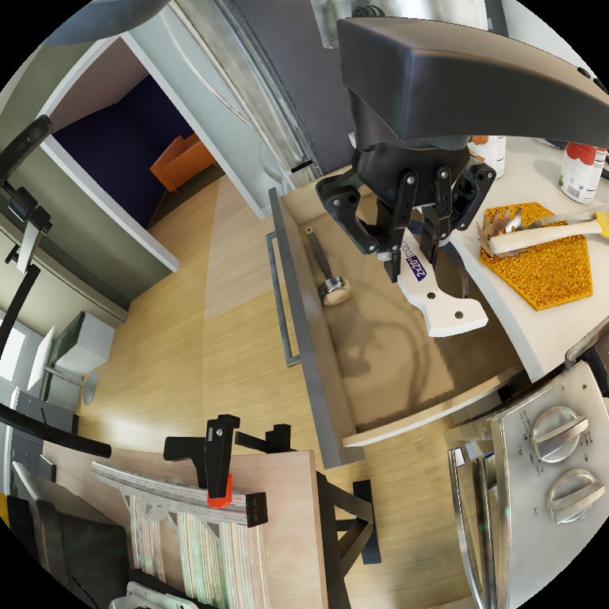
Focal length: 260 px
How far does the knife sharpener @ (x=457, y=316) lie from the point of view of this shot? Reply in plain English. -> Its depth is about 16.8 cm.
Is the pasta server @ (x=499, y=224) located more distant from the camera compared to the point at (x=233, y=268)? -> no
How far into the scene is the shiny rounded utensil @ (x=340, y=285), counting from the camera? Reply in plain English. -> Estimated at 49.4 cm.
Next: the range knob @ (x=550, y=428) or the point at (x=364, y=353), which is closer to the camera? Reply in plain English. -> The range knob @ (x=550, y=428), it seems.
